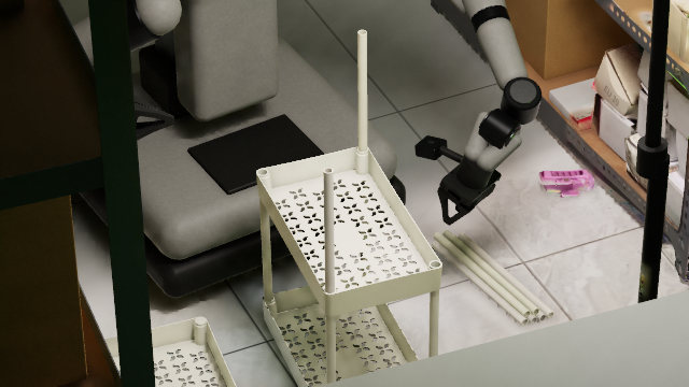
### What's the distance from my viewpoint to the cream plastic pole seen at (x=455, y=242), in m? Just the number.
4.45

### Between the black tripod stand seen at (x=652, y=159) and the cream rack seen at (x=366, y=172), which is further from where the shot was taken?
cream rack

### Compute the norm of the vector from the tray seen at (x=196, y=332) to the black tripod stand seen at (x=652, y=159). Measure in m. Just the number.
1.22

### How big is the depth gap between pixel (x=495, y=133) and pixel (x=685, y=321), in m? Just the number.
1.41

